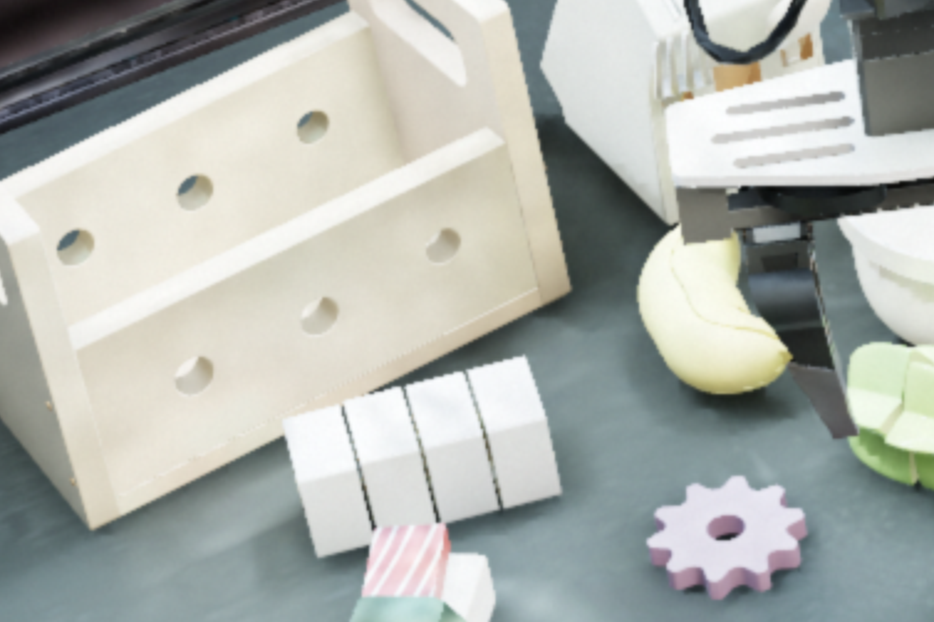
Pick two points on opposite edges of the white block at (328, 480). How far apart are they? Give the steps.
True size ≈ 5.1 cm
Endpoints: (311, 411), (345, 549)
Apparent size = √((345 − 311)² + (549 − 411)²) = 142 px
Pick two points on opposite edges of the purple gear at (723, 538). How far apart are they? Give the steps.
True size ≈ 5.4 cm
Endpoints: (649, 552), (804, 523)
Apparent size = √((804 − 649)² + (552 − 523)²) = 158 px
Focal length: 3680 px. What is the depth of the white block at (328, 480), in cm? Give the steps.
Distance from the camera = focal length × true size ÷ apparent size = 3680 × 5.1 ÷ 142 = 132.2 cm
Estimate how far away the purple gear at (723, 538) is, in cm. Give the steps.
Distance from the camera = focal length × true size ÷ apparent size = 3680 × 5.4 ÷ 158 = 125.8 cm
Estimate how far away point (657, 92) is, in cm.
134.5
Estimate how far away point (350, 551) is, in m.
1.307
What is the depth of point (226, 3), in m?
1.576
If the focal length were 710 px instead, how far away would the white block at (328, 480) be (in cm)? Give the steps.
Distance from the camera = focal length × true size ÷ apparent size = 710 × 5.1 ÷ 142 = 25.5 cm
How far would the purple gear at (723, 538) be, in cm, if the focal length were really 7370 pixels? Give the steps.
Distance from the camera = focal length × true size ÷ apparent size = 7370 × 5.4 ÷ 158 = 251.9 cm
